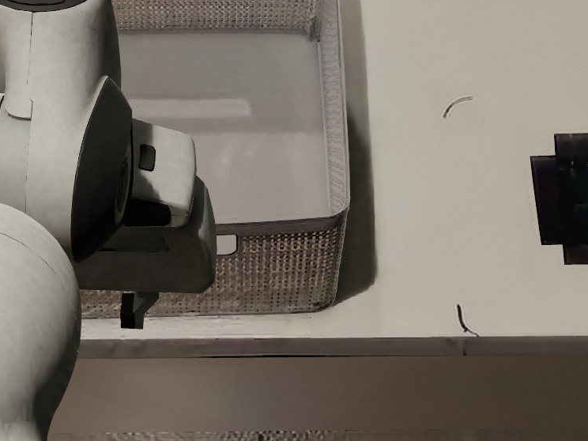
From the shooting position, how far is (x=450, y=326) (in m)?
2.124

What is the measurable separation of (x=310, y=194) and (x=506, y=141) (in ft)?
0.596

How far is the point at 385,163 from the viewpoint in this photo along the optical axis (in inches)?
88.48

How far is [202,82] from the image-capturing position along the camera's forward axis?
2304 mm

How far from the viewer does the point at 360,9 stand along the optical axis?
7.799ft

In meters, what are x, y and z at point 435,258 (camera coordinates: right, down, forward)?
(0.116, 0.031, 2.175)

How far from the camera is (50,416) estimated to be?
1209 millimetres

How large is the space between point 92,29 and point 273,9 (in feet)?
2.748

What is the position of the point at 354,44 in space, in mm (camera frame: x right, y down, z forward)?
(53, -155, 2346)

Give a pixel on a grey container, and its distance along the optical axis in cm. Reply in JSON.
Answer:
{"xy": [288, 175], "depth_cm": 223.0}

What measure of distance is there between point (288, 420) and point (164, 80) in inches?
31.65

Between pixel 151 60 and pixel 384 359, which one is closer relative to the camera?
pixel 151 60

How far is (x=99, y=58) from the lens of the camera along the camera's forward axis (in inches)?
59.76

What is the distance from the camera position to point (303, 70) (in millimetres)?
2316

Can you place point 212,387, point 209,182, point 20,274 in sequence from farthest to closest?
point 212,387
point 209,182
point 20,274

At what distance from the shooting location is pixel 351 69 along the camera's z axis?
2.324m

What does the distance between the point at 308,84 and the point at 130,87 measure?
0.154m

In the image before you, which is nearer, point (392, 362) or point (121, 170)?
point (121, 170)
